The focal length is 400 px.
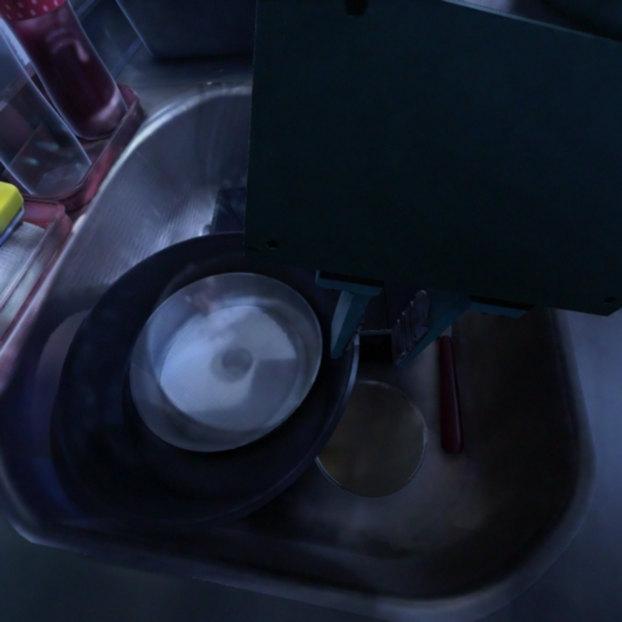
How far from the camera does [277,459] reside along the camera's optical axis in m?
0.269

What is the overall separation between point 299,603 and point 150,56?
544 mm

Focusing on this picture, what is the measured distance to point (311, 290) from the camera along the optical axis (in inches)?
11.65

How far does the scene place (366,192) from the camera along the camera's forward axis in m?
0.116

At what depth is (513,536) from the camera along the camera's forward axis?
7.40 inches

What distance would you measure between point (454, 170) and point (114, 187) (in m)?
0.329

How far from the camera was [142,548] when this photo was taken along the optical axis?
0.616 feet

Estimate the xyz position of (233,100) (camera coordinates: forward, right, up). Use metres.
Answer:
(0.412, -0.080, 0.218)

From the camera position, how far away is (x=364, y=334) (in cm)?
31.7

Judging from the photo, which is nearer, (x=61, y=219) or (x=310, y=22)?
(x=310, y=22)

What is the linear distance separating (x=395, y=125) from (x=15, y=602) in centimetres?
24.9

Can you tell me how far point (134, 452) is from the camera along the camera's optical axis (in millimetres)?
278

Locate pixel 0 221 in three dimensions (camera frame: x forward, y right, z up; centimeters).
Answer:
(26.4, -20.6, 5.9)

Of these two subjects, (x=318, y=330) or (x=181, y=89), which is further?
(x=181, y=89)

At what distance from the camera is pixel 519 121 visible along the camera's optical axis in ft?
0.312

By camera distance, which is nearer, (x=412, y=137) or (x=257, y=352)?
(x=412, y=137)

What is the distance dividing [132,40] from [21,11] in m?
0.223

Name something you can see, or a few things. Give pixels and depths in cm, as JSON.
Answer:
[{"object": "red handled utensil", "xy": [453, 431], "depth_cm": 31.2}, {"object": "round container", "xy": [222, 333], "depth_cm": 32.6}]
